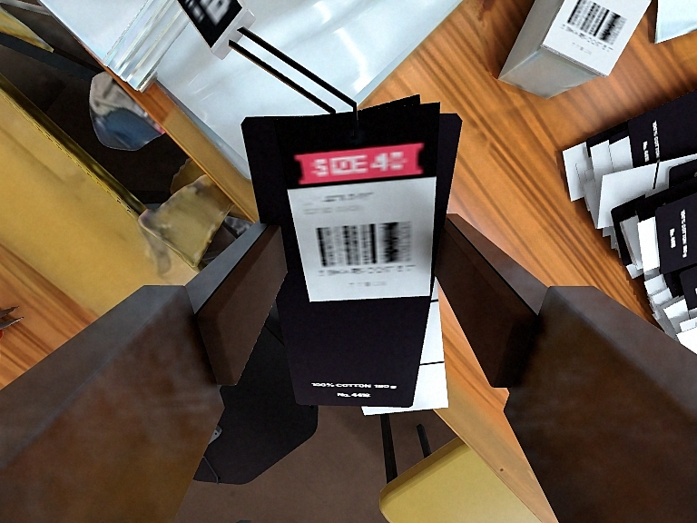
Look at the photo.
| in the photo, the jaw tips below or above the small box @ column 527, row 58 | Below. |
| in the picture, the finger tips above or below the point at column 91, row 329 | Above. |
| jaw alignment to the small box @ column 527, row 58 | Right 9.4 cm and up 6.3 cm. |
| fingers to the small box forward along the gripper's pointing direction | 11.4 cm. |
